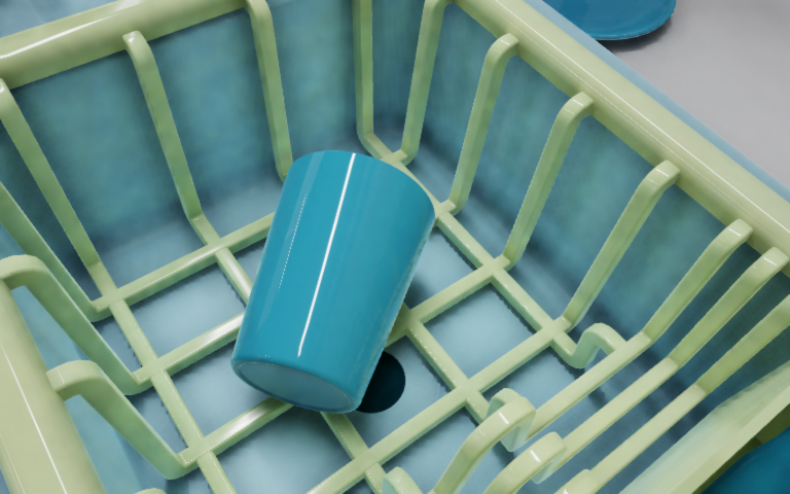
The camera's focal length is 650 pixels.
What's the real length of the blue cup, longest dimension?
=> 6 centimetres
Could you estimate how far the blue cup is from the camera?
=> 15 centimetres
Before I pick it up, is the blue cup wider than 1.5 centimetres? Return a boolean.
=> True
